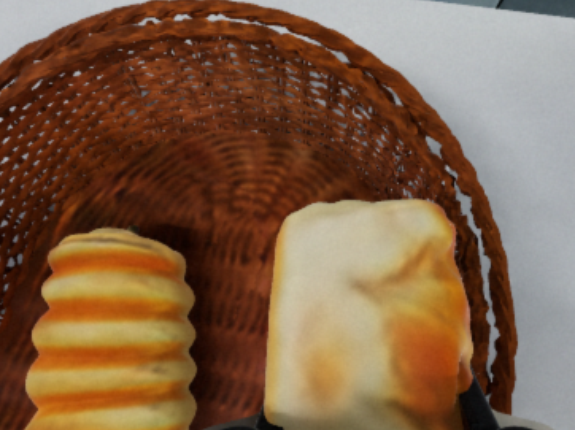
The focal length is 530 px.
From the viewpoint of this photo, the point at <494, 61> is 11 in away.
The camera sees the point at <234, 410> at a depth of 10 in.
The estimated distance from the point at <234, 410> to the point at <569, 13> is 46 in.
The point at <320, 310> lies at roughly 5 in from the camera.
As the crow flies, the point at <123, 43> to the point at <320, 310> is 6 in.
The camera's distance to the point at <569, 13> comes out to 43 in.
The point at <123, 43> lies at roughly 9 in from the camera.
